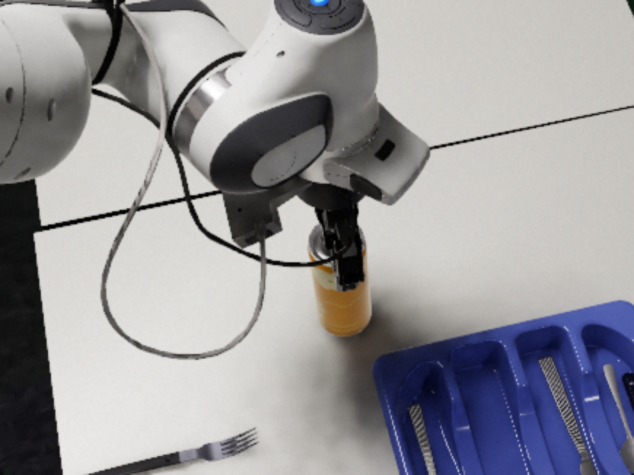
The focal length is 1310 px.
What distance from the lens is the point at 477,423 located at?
1323 mm

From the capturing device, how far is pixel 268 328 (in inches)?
55.20

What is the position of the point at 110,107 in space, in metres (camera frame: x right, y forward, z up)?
(-0.244, 1.578, 0.154)

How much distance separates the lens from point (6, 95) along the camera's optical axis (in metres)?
0.800

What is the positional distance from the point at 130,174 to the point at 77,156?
6.8 centimetres

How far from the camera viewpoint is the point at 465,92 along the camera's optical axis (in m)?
1.557

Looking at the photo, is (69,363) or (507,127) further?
(507,127)

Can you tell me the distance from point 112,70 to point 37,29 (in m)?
0.190

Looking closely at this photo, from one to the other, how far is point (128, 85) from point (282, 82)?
0.132 meters

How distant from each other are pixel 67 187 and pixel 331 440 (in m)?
0.442

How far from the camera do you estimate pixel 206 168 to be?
1.013 metres

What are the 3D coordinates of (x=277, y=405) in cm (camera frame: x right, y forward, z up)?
(-4.1, 135.2, -17.4)

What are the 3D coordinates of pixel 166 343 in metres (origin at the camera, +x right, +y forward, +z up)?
(-0.159, 1.402, -0.112)

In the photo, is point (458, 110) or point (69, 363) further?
point (458, 110)

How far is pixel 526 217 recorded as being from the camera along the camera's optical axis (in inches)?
57.26

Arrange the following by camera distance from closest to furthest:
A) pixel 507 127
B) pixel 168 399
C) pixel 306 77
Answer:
pixel 306 77 < pixel 168 399 < pixel 507 127

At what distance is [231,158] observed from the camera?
0.998m

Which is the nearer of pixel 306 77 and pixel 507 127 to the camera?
pixel 306 77

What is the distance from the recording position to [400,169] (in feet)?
3.622

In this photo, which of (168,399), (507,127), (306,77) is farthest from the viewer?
(507,127)

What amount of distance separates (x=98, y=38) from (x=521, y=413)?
22.93 inches

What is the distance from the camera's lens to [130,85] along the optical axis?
1.050m

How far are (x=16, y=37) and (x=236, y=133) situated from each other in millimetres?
220
